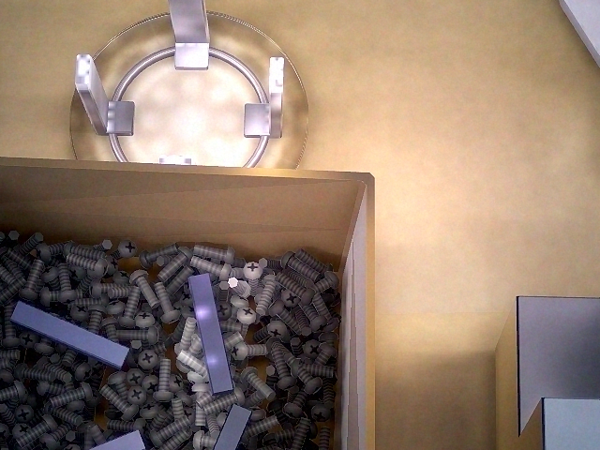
camera to the point at 171,49 distance pls
0.789 metres
Range to the point at 533,395?
0.659 metres
what is distance of the point at 193,314 to the camera
0.727 metres
How far away does the rectangular bar located at 90,349 sit from the point where this was shot?
0.712 metres
Determine the distance from the rectangular bar located at 90,349 to the point at 596,378.
0.207 metres
